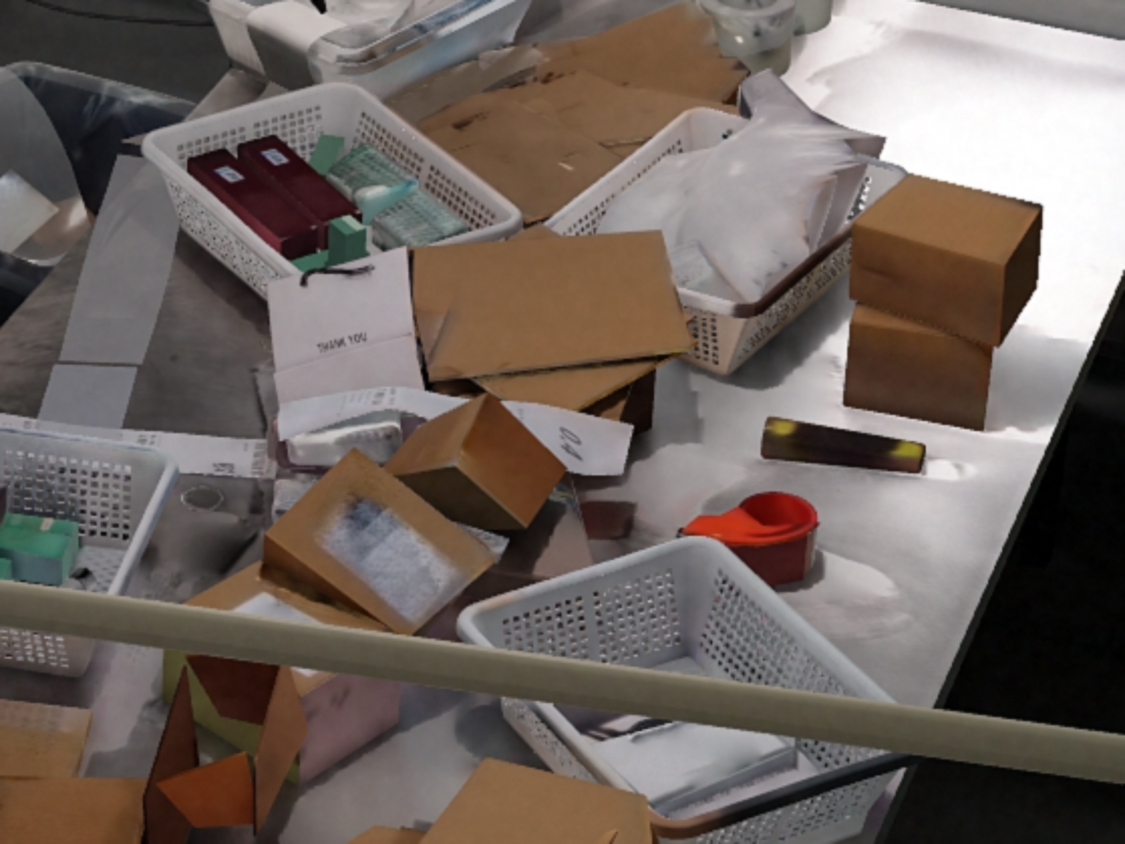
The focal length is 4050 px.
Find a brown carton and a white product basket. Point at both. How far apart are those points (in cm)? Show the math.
Brown carton: pixel (377, 524), depth ≈ 407.2 cm
White product basket: pixel (105, 550), depth ≈ 430.6 cm
Difference across the image ≈ 29.0 cm
Depth difference = 430.6 − 407.2 = 23.4 cm
Distance = √(difference across the image² + depth difference²) = √(29.0² + 23.4²) = 37.3 cm
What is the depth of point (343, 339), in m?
4.455
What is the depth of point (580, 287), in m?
4.528
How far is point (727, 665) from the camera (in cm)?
410.6
